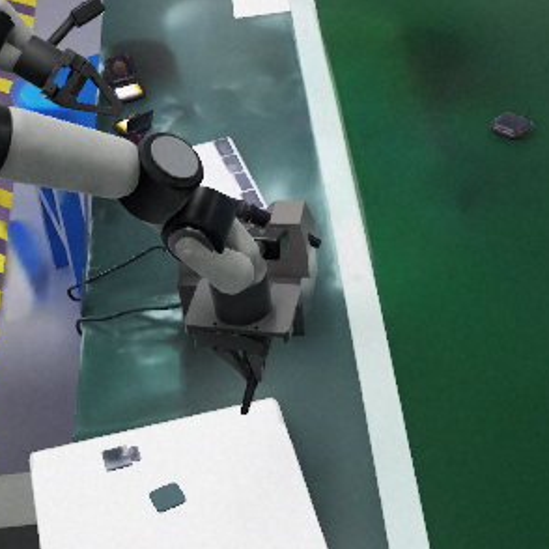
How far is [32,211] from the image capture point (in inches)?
121.03

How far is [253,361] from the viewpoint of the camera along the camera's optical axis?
4.266 feet

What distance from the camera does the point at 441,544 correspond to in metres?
1.29

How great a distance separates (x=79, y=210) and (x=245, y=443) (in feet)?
4.02

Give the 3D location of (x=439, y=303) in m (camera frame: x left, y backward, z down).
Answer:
(-0.188, -1.554, 0.033)

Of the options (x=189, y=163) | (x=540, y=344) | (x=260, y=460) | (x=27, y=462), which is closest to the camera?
(x=189, y=163)

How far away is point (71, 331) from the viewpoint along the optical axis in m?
2.74

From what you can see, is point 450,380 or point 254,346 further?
point 450,380

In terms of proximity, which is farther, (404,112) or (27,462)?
(27,462)

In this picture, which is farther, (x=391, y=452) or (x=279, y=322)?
(x=391, y=452)

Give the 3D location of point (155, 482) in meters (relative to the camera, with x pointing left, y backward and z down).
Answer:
(0.119, -1.359, 0.210)

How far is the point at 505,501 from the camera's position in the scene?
4.333 feet

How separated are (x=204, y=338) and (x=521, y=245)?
0.50 metres

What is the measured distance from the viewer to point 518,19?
6.639 ft

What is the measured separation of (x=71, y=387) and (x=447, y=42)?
3.439 ft

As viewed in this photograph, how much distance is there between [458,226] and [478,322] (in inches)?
6.89

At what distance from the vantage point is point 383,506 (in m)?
1.32

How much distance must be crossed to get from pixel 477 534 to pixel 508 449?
11.6 cm

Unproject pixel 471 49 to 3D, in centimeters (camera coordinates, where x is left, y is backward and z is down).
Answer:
(-28.1, -197.2, -32.1)

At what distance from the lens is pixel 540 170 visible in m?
1.73

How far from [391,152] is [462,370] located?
1.389ft

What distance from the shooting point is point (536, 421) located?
1399 millimetres

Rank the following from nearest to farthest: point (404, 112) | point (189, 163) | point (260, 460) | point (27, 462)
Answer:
point (189, 163), point (260, 460), point (404, 112), point (27, 462)
